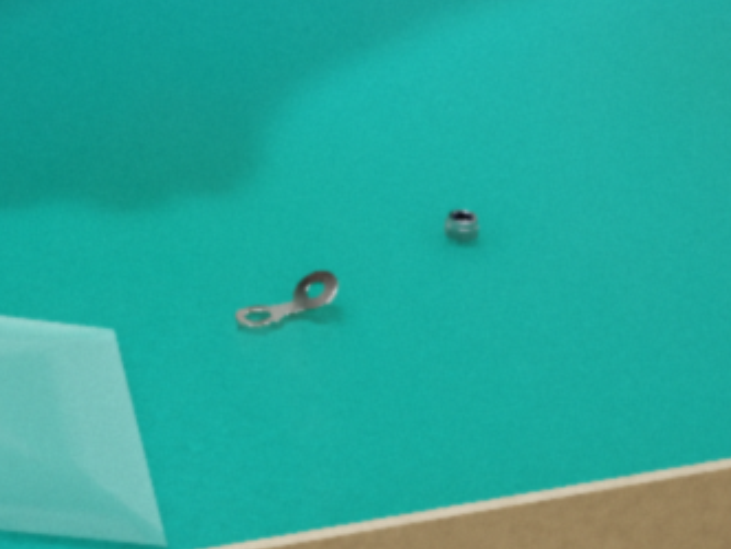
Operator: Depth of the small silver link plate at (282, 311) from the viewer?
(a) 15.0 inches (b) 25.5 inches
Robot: b
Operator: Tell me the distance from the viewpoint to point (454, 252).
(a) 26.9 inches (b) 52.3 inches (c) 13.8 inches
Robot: a
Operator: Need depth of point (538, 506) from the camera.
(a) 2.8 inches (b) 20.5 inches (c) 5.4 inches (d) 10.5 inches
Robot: b
